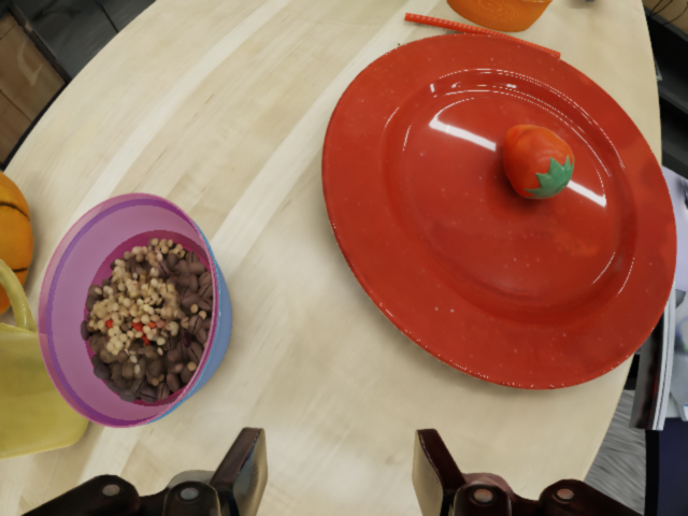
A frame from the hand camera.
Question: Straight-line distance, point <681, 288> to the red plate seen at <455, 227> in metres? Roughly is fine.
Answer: Approx. 0.47 m

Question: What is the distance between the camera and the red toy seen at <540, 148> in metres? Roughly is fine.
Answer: Approx. 0.17 m

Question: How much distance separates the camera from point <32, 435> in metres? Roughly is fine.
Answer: Approx. 0.12 m

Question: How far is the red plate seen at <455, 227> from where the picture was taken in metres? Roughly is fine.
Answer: Approx. 0.20 m

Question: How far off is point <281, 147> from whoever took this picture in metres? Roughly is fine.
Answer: Approx. 0.23 m

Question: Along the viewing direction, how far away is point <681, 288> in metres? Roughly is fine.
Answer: Approx. 0.35 m

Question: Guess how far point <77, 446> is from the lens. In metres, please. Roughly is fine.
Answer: Approx. 0.17 m

